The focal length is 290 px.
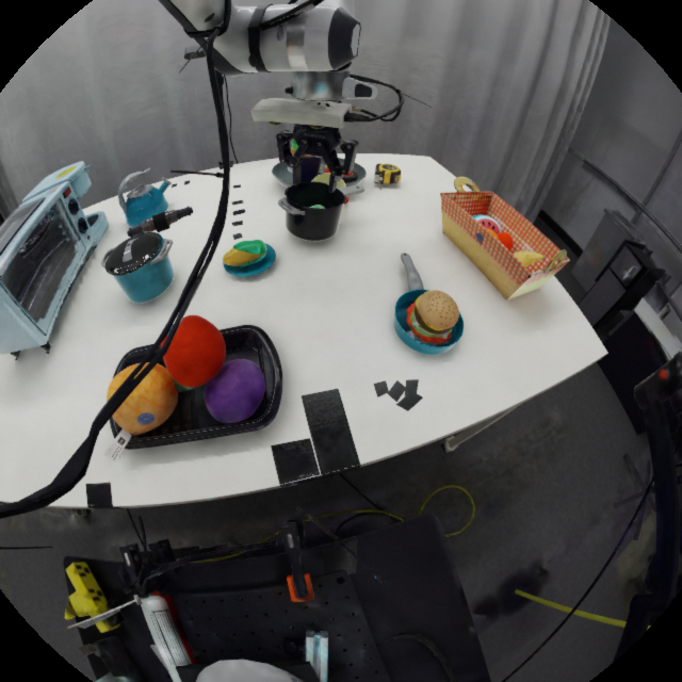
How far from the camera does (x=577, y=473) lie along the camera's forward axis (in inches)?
40.45

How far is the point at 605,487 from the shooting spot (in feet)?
3.176

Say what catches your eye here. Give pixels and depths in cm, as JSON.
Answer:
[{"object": "purple plush toy", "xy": [225, 400], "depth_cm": 29.7}, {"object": "checkered basket", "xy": [509, 275], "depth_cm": 46.3}, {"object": "light blue toaster oven", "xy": [49, 265], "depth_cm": 34.2}, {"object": "black pot", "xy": [298, 221], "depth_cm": 49.6}, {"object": "teal pot", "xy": [158, 280], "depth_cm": 42.2}, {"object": "lid", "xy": [135, 246], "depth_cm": 38.7}]

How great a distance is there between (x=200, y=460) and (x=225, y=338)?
17.0cm

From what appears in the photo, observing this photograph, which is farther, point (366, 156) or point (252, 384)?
point (366, 156)

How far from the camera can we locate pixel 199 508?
0.890m

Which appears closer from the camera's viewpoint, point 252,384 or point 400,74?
point 252,384

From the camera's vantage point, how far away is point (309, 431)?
34.8 cm

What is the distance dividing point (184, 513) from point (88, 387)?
816 mm

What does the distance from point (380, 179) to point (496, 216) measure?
12.48 inches

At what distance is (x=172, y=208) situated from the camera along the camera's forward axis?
614mm

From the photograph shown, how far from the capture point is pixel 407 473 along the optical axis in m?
1.043

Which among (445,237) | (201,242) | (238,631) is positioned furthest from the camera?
(445,237)

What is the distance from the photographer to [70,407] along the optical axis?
315mm

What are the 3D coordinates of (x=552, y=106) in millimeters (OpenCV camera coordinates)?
(1290, -1433, 1010)

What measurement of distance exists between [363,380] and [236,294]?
255mm

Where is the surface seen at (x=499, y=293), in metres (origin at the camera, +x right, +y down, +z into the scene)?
(0.317, -0.095, 0.518)

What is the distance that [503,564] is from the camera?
816 millimetres
